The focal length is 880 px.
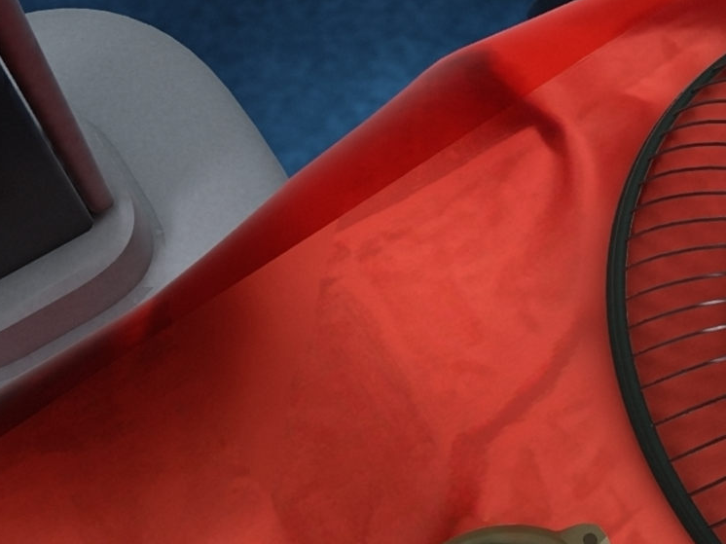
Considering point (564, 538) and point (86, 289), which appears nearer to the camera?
point (564, 538)

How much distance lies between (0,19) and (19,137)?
0.115m

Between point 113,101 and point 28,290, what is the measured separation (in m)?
0.256

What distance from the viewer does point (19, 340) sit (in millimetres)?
776

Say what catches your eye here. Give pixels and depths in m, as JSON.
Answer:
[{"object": "black fan grille", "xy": [672, 494], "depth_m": 0.272}]

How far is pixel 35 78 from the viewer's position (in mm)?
564

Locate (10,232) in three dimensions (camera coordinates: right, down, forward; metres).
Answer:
(-0.282, -0.032, 0.698)

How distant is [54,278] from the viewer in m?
0.763

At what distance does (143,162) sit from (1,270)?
0.203 m

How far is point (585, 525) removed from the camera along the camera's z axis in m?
0.248

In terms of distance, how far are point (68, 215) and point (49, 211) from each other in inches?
1.06

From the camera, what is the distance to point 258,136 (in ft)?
3.117

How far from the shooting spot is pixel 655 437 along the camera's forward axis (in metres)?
0.277

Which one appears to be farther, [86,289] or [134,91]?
[134,91]

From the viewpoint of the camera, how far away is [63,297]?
2.507 feet

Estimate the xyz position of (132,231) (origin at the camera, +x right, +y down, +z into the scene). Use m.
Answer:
(-0.207, -0.037, 0.789)

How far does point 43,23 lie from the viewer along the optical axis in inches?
38.19

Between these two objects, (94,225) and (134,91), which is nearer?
(94,225)
